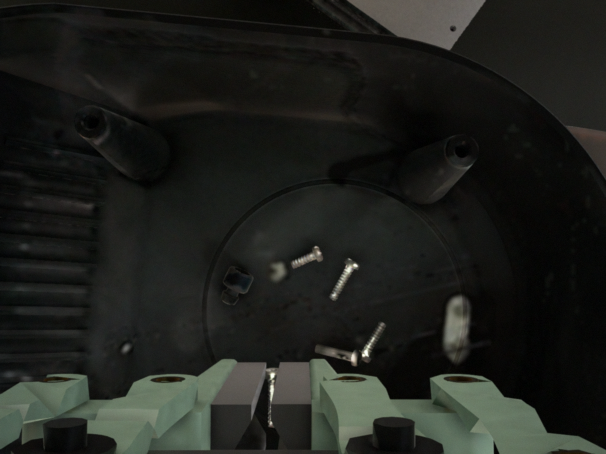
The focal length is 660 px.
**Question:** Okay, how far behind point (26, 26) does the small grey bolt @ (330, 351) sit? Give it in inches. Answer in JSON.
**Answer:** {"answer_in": 1.7}

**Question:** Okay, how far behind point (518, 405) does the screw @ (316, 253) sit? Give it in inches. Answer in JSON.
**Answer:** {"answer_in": 4.8}

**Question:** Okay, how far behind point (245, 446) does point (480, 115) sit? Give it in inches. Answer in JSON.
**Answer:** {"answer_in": 1.7}

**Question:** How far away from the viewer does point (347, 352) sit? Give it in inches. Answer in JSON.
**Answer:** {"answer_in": 8.4}

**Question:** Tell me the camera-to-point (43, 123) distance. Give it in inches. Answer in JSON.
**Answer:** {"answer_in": 7.8}

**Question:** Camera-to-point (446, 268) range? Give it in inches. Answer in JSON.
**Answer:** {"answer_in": 8.7}

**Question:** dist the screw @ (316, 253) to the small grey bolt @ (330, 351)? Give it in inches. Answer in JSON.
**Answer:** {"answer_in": 1.3}

